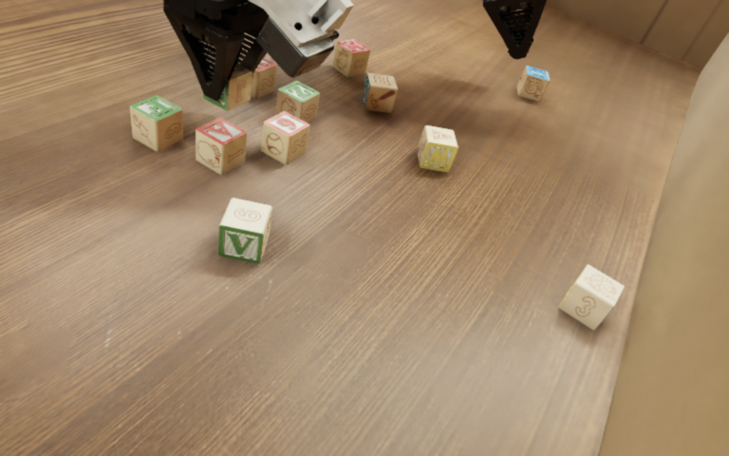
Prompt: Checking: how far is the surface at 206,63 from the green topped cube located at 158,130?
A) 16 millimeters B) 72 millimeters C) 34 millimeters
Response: B

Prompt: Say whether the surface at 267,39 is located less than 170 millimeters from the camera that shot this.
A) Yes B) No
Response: B

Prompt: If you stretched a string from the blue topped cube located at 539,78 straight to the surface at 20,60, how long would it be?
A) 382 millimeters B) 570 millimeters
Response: B

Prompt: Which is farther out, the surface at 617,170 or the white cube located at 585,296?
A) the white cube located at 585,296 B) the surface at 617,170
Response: B

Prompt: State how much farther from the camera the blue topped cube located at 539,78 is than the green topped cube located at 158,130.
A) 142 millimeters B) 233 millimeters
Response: B

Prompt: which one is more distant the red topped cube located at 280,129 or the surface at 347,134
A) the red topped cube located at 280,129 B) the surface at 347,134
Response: B

